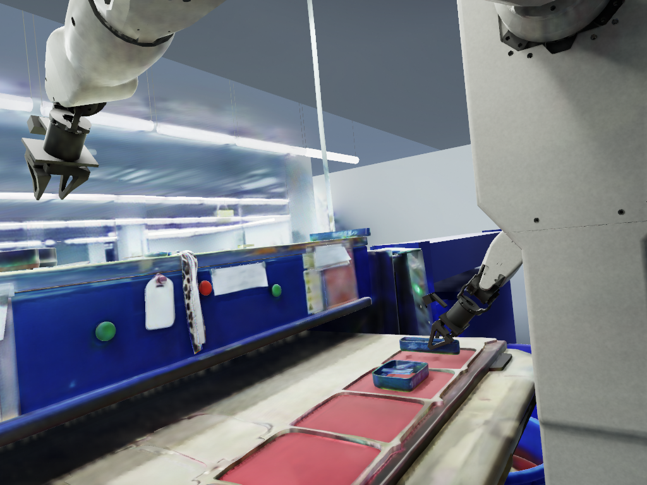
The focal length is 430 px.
Give me the depth of the paper note located at [324, 256]. A rough figure will do. Use a full sentence.
=> The paper note located at [324, 256] lies at roughly 141 cm from the camera.
distance camera the white hanging tag located at [156, 307]
A rough figure will do. Use a full sentence.
=> The white hanging tag located at [156, 307] lies at roughly 89 cm from the camera.
the depth at the spot at pixel [217, 347]? A rough figure will do. Tell me briefly.
=> The spot at pixel [217, 347] sits 103 cm from the camera.
Say the depth of the spot at pixel [538, 137]. A rough figure will do. Answer in a sentence.
=> The camera's distance to the spot at pixel [538, 137] comes out to 64 cm.
quick check: the spot at pixel [609, 411] or the spot at pixel [325, 375] closer to cam? Use a full sentence.
=> Depth-wise, of the spot at pixel [609, 411] and the spot at pixel [325, 375], the nearer is the spot at pixel [609, 411].
